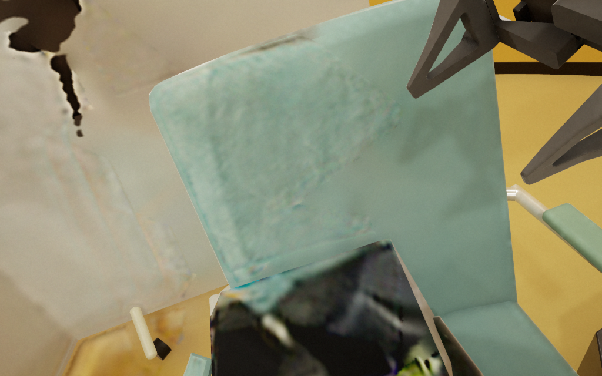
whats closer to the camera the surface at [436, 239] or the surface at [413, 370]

Going with the surface at [413, 370].

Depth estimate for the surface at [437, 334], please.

Roughly 0.538 meters from the viewpoint.

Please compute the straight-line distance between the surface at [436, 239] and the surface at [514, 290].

About 0.193 meters apart.

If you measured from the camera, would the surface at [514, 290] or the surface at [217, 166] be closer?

The surface at [217, 166], it seems.

